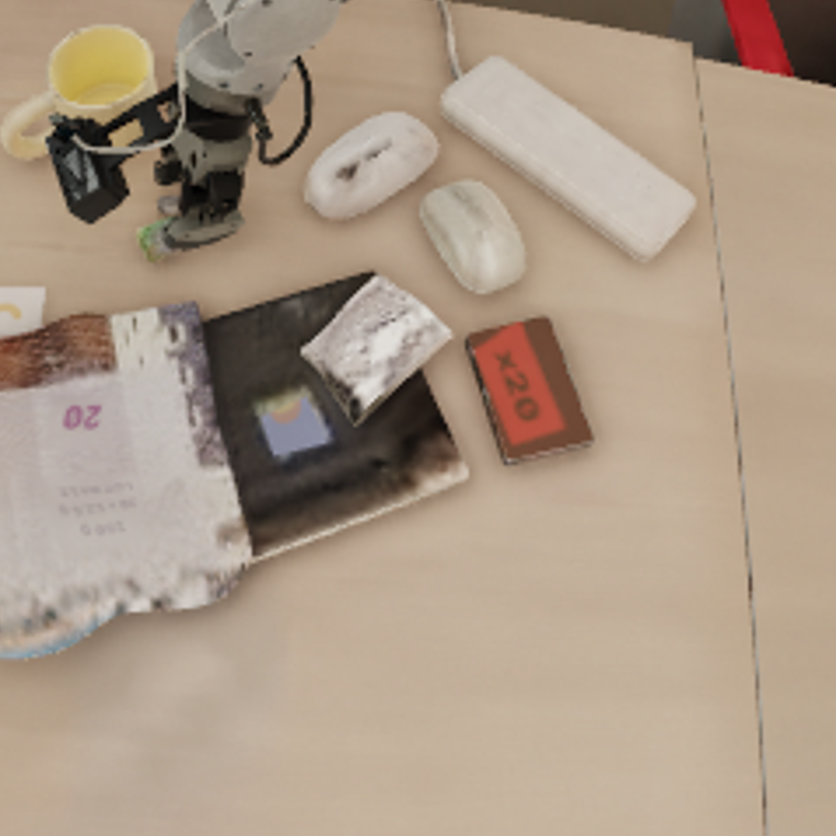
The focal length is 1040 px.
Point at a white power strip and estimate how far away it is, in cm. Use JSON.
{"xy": [557, 131], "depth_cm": 91.6}
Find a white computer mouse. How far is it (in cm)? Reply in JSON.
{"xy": [362, 183], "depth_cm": 84.5}
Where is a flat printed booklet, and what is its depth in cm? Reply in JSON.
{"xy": [57, 526], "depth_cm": 67.0}
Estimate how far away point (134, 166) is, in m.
0.831
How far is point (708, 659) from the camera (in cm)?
80.0
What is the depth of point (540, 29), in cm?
99.9
